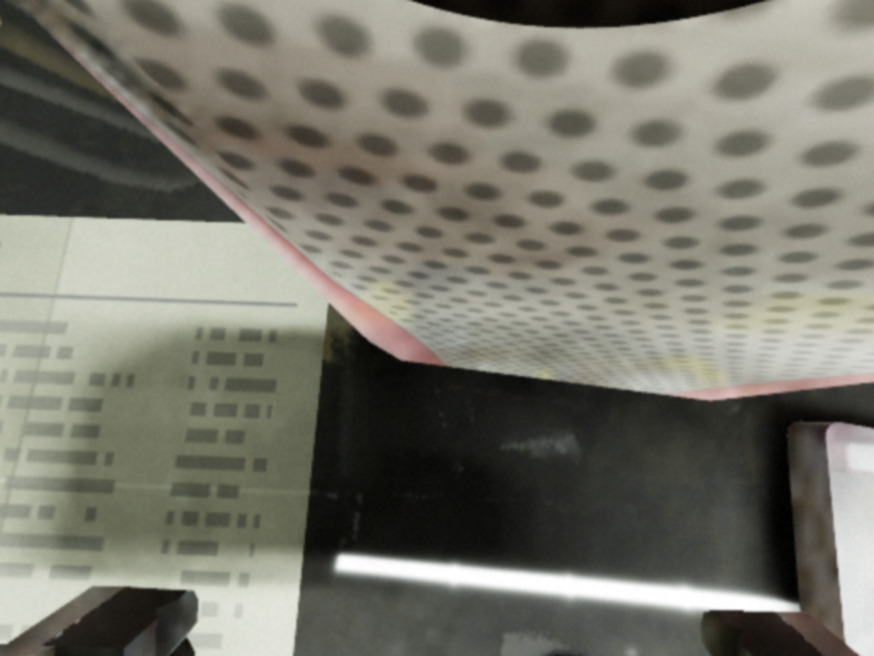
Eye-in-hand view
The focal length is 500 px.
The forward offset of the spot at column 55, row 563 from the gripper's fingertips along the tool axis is 36 millimetres.
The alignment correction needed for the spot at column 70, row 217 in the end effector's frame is 103 millimetres left and 79 millimetres up.
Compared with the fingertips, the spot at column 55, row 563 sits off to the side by 91 millimetres left.
